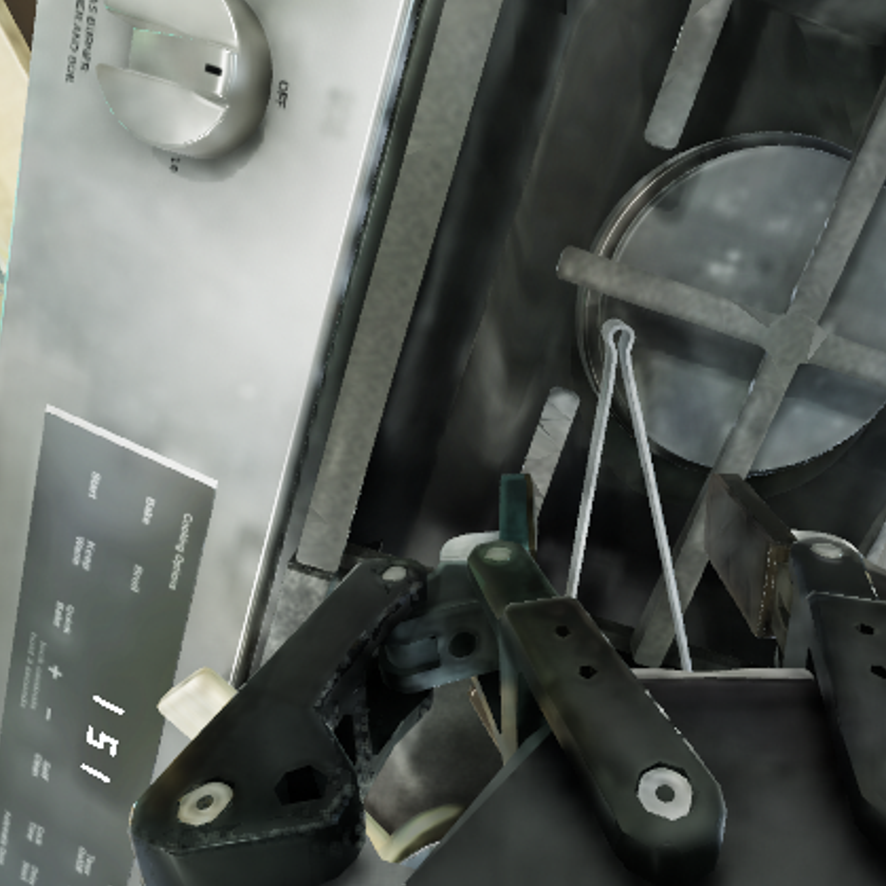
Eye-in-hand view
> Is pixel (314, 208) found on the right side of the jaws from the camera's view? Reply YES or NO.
NO
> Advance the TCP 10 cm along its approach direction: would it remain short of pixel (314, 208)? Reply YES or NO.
NO
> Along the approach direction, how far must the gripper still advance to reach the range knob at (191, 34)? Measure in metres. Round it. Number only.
0.07
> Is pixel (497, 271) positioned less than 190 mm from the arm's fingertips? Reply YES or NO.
YES
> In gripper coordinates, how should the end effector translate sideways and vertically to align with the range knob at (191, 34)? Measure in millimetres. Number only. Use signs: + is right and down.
-120, -120
